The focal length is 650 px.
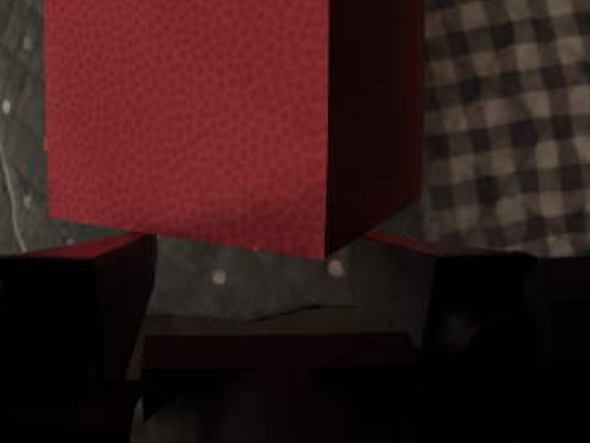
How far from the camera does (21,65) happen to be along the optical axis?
37.2 cm

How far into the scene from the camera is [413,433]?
11.1cm

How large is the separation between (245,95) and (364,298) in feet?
0.23

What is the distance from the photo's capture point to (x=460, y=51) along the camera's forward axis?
10.42 inches

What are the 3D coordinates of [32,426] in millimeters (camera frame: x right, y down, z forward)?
(-52, 43, 121)

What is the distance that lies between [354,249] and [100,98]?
8.9 centimetres

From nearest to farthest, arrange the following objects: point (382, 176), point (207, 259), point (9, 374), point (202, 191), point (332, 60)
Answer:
1. point (9, 374)
2. point (332, 60)
3. point (202, 191)
4. point (382, 176)
5. point (207, 259)

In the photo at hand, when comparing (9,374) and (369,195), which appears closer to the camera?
(9,374)

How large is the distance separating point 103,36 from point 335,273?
0.17m

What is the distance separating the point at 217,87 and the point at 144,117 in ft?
0.09

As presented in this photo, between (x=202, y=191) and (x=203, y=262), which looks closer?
(x=202, y=191)

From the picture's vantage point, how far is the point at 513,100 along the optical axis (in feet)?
0.86

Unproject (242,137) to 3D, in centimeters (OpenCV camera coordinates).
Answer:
(-1.4, -2.2, 17.0)

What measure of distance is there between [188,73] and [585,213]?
0.18 m

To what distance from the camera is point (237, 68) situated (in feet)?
0.55

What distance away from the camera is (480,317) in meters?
0.14

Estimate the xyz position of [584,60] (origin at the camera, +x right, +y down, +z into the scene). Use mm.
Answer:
(120, -63, 245)

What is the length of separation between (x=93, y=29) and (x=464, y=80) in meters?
0.16

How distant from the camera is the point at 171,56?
0.17 m

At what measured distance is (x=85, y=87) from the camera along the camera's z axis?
7.47 inches

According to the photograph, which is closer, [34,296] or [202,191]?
[34,296]

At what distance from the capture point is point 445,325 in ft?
0.48

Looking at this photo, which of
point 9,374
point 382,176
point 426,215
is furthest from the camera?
point 426,215
